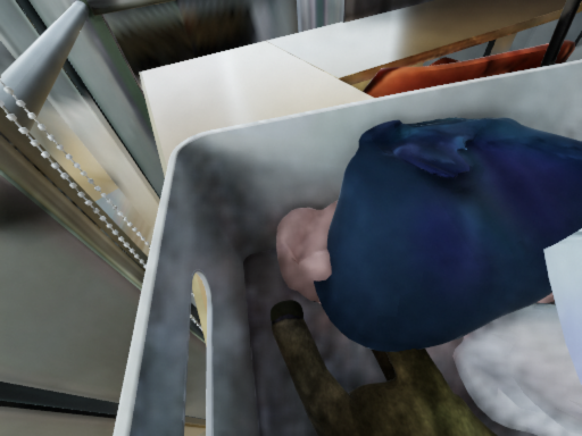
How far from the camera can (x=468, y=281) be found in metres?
0.138

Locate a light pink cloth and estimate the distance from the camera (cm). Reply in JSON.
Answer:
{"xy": [306, 260], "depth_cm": 21.0}

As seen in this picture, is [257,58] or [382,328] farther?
[257,58]

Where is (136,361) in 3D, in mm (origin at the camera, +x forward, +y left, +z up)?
(87, 53, -50)

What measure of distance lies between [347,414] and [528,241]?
0.475 feet

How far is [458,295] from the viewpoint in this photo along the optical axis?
5.57 inches

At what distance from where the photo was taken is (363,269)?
0.545ft

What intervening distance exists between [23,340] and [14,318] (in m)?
0.036

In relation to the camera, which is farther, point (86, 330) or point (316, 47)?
point (316, 47)

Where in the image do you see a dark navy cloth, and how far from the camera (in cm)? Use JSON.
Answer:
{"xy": [465, 232], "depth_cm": 14.5}

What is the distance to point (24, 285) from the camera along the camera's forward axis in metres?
0.198

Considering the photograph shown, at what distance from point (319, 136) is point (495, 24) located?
1029mm

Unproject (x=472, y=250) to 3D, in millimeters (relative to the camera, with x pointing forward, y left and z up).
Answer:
(140, -101, -18)

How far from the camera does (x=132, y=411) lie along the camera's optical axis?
0.078 metres

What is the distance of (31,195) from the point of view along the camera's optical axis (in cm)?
16.0

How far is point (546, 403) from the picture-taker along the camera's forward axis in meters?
0.148

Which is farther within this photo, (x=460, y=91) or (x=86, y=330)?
(x=86, y=330)

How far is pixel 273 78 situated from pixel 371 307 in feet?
2.226

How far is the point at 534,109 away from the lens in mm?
235
